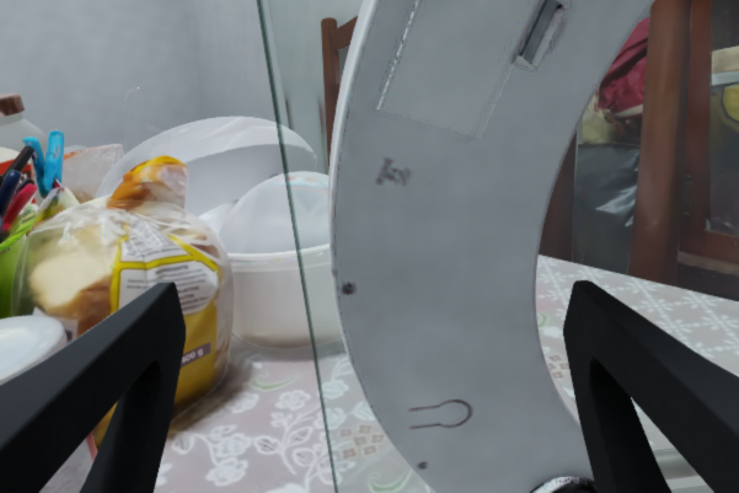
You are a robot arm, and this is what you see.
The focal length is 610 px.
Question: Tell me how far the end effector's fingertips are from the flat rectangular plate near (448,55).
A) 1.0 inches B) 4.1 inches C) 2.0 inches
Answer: C

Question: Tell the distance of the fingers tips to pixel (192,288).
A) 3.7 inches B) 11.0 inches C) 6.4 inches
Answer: B

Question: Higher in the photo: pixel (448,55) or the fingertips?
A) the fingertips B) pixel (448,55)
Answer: B

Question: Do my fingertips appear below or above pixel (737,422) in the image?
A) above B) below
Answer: A

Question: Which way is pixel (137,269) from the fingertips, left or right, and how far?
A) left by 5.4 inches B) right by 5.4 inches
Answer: A

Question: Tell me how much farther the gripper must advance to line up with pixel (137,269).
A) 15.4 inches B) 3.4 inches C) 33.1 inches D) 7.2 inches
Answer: D

